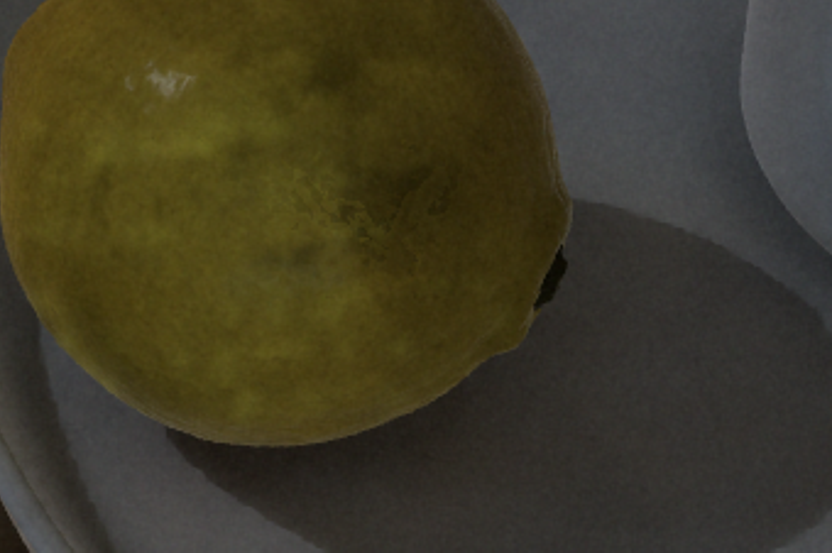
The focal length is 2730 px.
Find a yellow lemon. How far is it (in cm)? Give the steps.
Pixel: (299, 86)
Edge pixels: (2, 235), (547, 102)
Apparent size = √((547 - 2)² + (235 - 102)²) = 561 px
True size ≈ 6.6 cm
Depth = focal length · true size / apparent size = 2730 · 6.6 / 561 = 32.1 cm
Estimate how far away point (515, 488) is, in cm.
34.1
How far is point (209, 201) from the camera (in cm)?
30.3
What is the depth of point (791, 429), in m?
0.349
